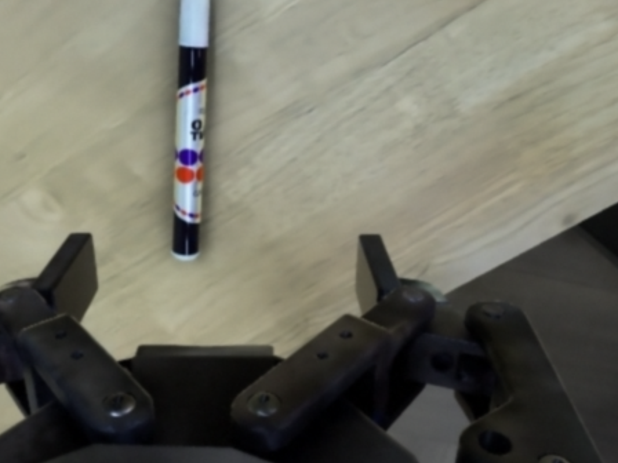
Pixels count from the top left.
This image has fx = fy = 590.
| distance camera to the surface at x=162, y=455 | 7.1 centimetres |
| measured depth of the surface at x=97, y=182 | 32.4 centimetres |
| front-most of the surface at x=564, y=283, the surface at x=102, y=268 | the surface at x=102, y=268 |
